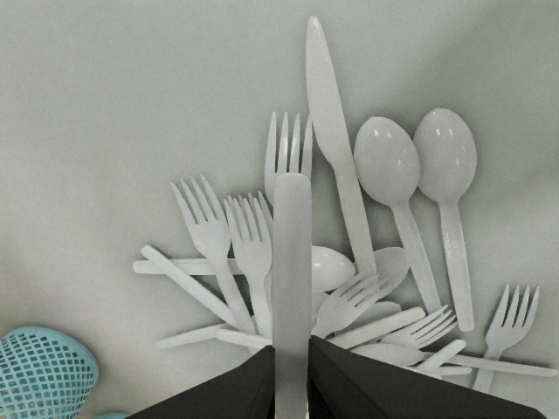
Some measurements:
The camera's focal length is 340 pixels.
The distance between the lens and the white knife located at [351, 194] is 7.5 inches.
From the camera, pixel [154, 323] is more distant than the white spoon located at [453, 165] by 3.4 inches.
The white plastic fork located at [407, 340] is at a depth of 9.3 inches.
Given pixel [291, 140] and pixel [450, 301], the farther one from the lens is pixel [450, 301].
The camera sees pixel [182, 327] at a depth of 10.3 inches.
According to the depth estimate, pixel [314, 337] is 4.0 inches from the camera.
